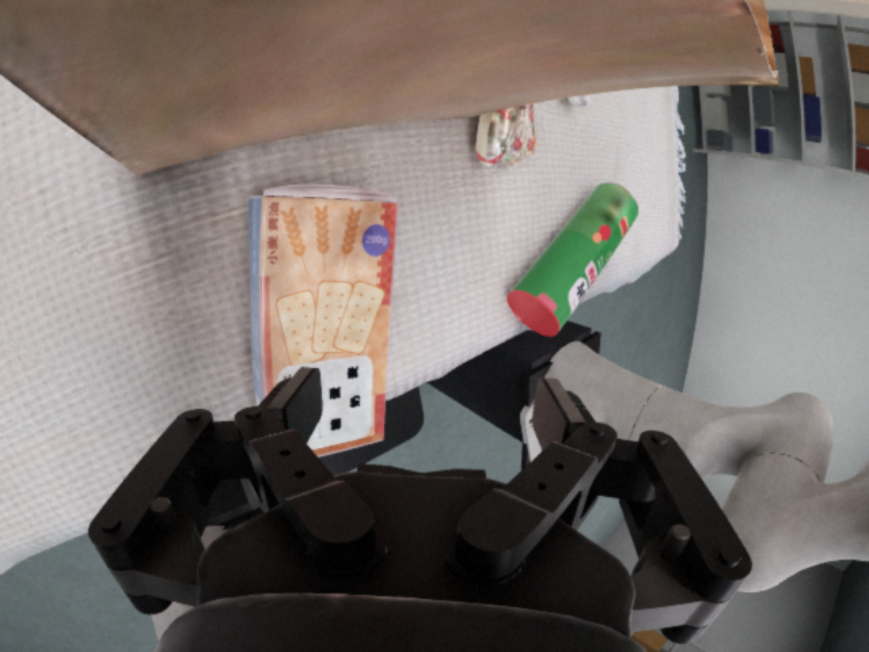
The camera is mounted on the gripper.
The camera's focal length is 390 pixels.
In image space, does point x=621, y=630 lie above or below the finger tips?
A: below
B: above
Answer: A: below
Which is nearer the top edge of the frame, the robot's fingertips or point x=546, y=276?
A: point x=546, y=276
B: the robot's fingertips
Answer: A: point x=546, y=276
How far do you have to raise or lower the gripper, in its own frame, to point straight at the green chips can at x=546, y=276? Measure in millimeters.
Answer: 10 millimetres up
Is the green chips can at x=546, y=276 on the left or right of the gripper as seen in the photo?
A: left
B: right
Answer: B: right
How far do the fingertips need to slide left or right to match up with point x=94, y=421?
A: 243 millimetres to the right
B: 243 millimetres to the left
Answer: B: 243 millimetres to the left
